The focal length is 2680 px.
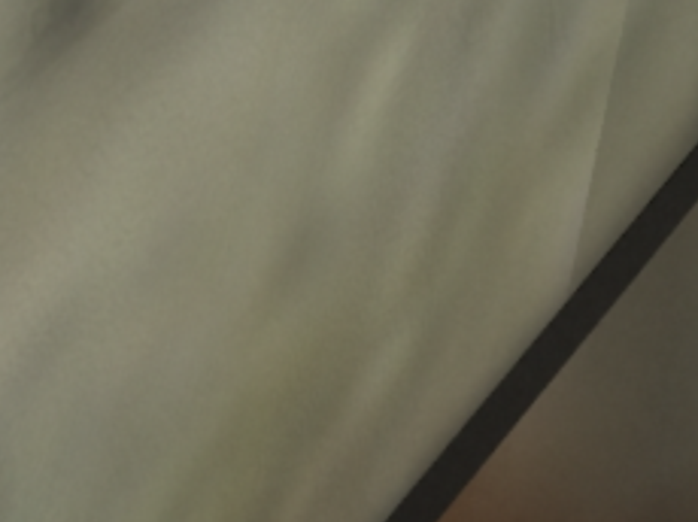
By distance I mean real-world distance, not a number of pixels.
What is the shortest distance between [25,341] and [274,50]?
0.299 meters

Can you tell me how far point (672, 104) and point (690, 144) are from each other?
0.516ft

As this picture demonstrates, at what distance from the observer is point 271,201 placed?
2.010m

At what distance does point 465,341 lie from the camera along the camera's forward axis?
8.585 feet

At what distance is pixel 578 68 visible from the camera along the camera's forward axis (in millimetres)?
2557

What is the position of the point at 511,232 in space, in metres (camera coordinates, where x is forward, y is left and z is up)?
(2.594, -0.157, 0.028)

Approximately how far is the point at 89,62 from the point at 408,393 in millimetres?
934

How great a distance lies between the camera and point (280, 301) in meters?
2.119

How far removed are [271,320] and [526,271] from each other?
631 millimetres

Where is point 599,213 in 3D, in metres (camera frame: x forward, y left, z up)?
(2.852, -0.267, 0.050)

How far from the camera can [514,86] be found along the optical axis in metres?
2.408

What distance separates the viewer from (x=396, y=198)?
2.256 m

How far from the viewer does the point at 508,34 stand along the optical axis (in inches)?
91.79

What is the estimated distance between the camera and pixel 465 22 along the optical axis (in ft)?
7.288

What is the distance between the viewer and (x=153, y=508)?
206.6 cm

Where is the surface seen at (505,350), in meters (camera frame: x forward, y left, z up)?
(2.756, -0.161, -0.092)
